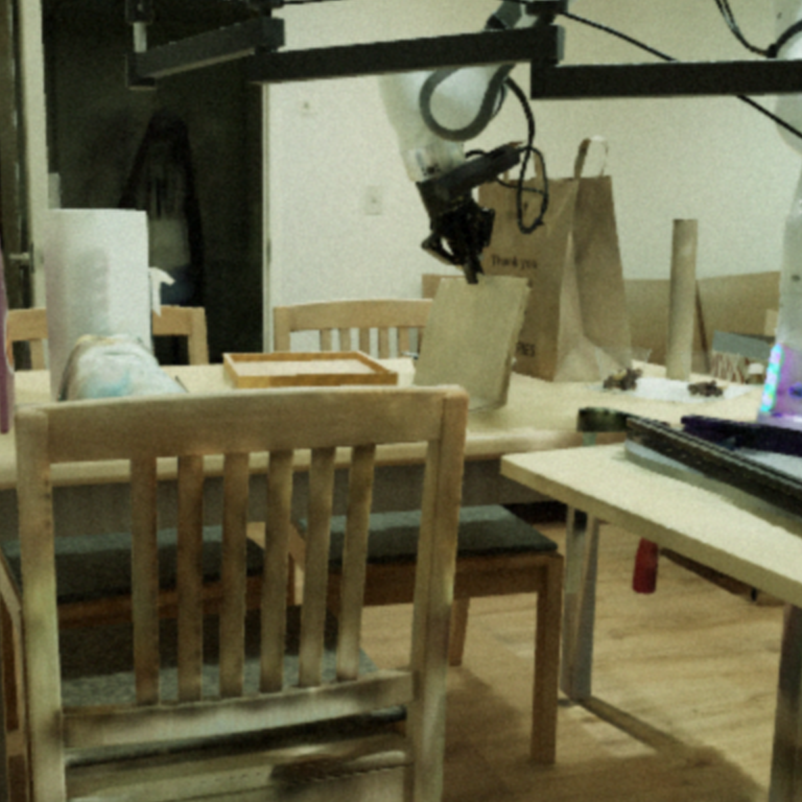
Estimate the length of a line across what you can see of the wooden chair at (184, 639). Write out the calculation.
Physical span: about 46.6 cm
Edge pixels: (25, 639), (449, 639)
Span in pixels = 449 - 25 = 424 px
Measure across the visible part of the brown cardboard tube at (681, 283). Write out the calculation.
Physical span: about 27.7 cm
Edge pixels: (677, 379), (685, 219)
Span in pixels = sqrt((685 - 677)^2 + (379 - 219)^2) = 160 px
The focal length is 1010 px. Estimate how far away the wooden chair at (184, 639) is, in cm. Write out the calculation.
Depth = focal length * physical span / span in pixels = 1010 * 46.6 / 424 = 111.0 cm
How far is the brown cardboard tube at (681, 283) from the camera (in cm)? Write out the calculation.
Depth = focal length * physical span / span in pixels = 1010 * 27.7 / 160 = 174.9 cm
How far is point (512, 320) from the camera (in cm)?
145.8
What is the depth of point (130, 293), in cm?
139.3
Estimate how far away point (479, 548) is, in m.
1.871
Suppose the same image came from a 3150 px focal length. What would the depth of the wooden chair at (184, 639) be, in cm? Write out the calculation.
Depth = focal length * physical span / span in pixels = 3150 * 46.6 / 424 = 346.2 cm
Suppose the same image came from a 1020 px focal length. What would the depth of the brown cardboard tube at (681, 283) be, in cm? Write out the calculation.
Depth = focal length * physical span / span in pixels = 1020 * 27.7 / 160 = 176.6 cm
